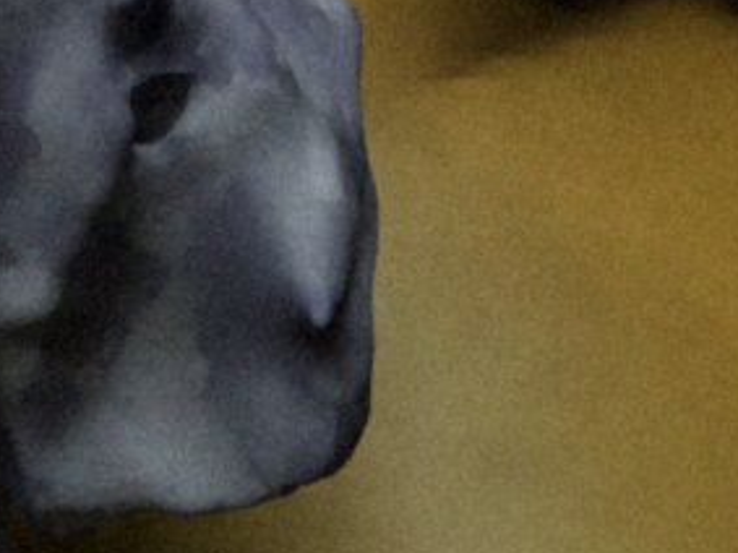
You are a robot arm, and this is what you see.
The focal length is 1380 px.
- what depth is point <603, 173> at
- 33.4 centimetres
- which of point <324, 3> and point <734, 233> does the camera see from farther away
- Point <734, 233>
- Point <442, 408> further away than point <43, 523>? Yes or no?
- Yes
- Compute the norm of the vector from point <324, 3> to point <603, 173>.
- 15.5 centimetres
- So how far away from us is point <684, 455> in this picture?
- 28.9 centimetres
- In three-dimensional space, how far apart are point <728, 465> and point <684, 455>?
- 0.9 centimetres
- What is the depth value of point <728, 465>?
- 28.9 centimetres
